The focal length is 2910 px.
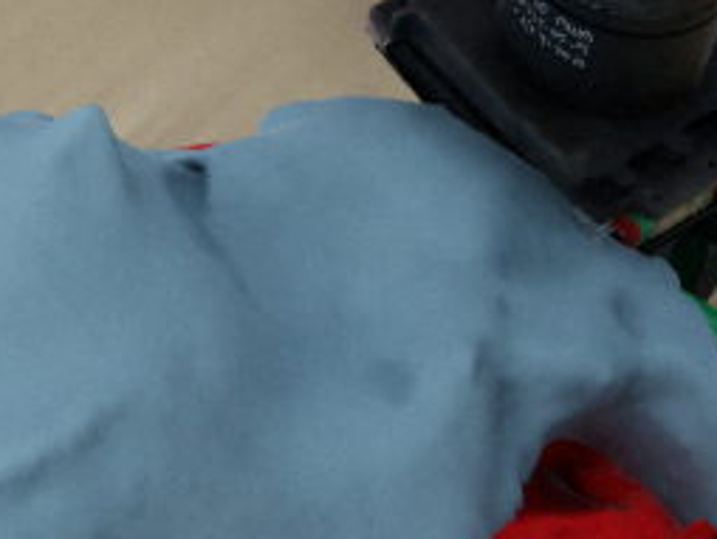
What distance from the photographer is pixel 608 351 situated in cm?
70.9

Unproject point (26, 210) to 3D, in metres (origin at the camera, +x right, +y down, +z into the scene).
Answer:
(-0.072, -0.013, 0.631)

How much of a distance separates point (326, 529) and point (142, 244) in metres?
0.077

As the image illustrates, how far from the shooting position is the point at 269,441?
65.3 cm

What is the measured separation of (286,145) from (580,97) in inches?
3.01

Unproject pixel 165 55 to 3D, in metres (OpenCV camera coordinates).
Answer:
(-0.069, -0.076, 1.038)

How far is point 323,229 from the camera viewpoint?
71.4cm

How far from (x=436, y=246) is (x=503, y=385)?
42 mm

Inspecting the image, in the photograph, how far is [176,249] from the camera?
65.5cm

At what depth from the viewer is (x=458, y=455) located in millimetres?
678

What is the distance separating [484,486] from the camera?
68.4 cm

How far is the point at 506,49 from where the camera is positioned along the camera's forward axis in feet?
2.461

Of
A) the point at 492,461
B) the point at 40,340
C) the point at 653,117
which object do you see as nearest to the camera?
the point at 40,340

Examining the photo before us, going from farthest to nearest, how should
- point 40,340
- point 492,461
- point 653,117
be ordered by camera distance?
point 653,117
point 492,461
point 40,340

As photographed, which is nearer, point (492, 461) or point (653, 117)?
point (492, 461)

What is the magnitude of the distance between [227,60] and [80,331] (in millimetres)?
408

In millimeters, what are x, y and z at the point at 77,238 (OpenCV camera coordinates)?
(-61, -7, 634)

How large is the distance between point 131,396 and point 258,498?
4.4cm

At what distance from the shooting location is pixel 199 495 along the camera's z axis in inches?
24.83

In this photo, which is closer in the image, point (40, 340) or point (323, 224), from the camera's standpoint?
point (40, 340)

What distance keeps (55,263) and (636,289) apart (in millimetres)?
169

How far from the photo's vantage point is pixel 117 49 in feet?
3.444

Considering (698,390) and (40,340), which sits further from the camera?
(698,390)
